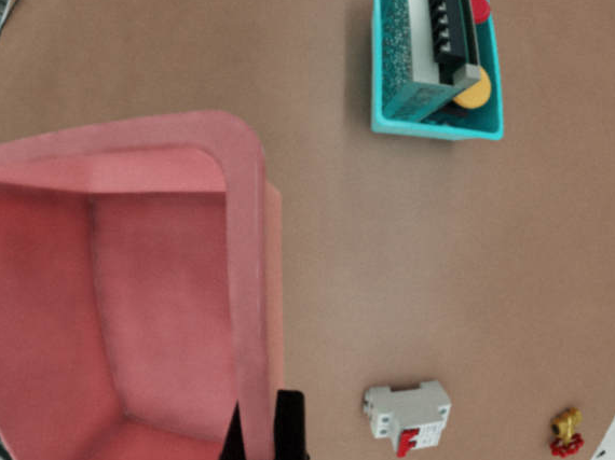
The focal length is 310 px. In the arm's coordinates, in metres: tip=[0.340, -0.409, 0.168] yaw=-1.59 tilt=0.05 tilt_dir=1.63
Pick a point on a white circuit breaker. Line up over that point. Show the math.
White circuit breaker: at (413, 421)
Where the gripper would land: (304, 251)
Gap right in the image ≈ 0.106 m
Gap up in the image ≈ -0.157 m
Image right, in the arm's axes = (cos(yaw), sin(yaw)) = (cos(-1.59), sin(-1.59)) = (-0.019, -1.000)
Image up, in the arm's axes = (-sin(yaw), cos(yaw)) = (1.000, -0.019)
Move = gap right × image right + gap up × image up = 0.106 × (-0.019, -1.000) + (-0.157) × (1.000, -0.019) = (-0.159, -0.103) m
Target = tip + move = (0.340, -0.409) + (-0.159, -0.103) = (0.181, -0.512) m
Distance to move = √((-0.159)² + (-0.103)²) = 0.189 m
Already lined up (within 0.02 m)? 0.189 ≥ 0.02, so no
